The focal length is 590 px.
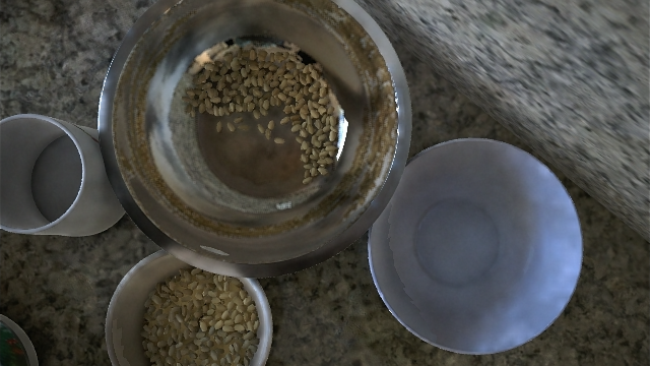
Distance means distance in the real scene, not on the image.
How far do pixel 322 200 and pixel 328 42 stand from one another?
0.447 ft

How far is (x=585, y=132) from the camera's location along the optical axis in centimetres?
42.3

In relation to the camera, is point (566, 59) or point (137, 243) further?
point (137, 243)

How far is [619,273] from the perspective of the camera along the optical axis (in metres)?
0.523

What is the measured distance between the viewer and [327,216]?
49.4cm

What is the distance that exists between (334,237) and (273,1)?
7.96 inches

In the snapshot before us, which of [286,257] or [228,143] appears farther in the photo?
[228,143]

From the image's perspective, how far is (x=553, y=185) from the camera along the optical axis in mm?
469

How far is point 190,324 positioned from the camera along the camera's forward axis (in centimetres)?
48.4

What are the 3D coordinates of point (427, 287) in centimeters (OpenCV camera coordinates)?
(8.9, 9.1, 51.3)

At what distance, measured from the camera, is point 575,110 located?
0.404 meters

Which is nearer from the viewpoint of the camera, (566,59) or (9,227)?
(566,59)

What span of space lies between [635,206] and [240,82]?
1.149ft

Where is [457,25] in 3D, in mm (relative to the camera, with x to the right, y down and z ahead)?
(95, -112, 420)

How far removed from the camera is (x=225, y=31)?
1.672ft

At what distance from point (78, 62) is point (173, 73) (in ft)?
0.324

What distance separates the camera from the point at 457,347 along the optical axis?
45.8 cm
